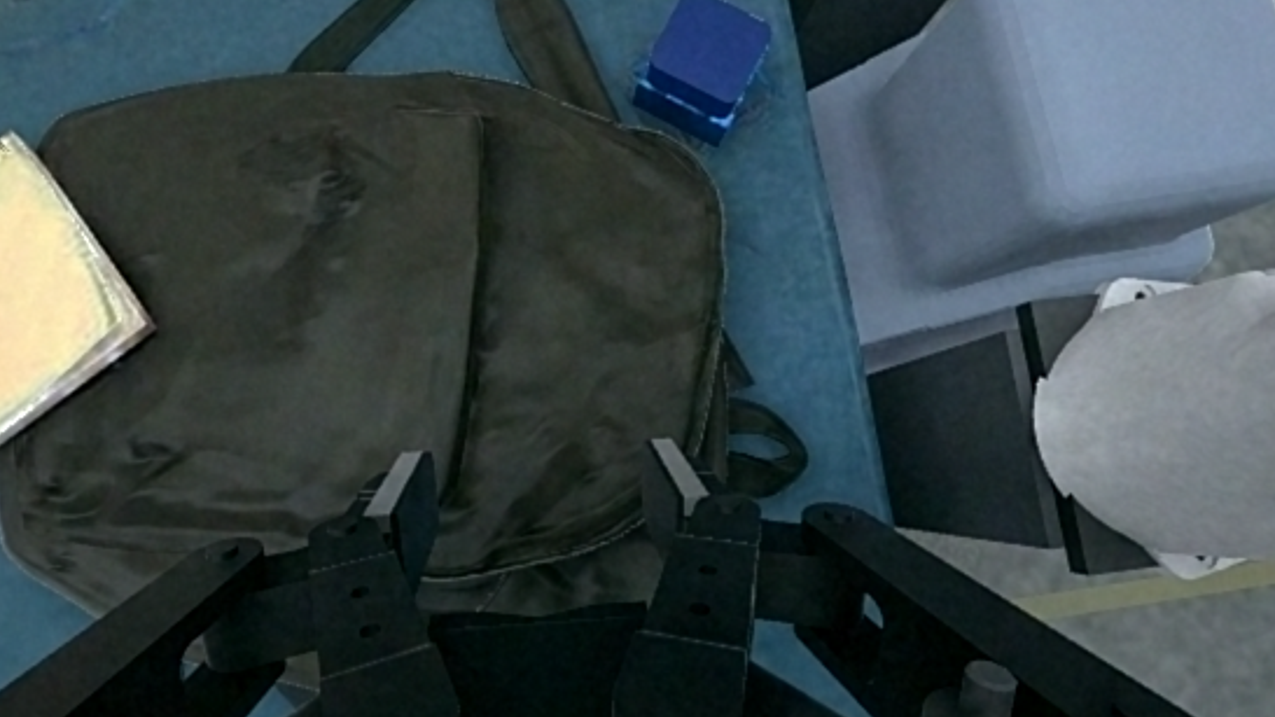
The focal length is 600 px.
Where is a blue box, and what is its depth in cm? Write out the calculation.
Location: (699, 50)
Endpoints: (656, 41), (746, 88)
Size in pixels = sqrt((746 - 656)**2 + (88 - 41)**2) = 102 px
Real size ~ 6.0 cm
Distance from the camera = focal length * real size / size in pixels = 600 * 6.0 / 102 = 35.3 cm
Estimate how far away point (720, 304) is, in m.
0.349
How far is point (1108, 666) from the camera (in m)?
0.070
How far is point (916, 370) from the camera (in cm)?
48.6
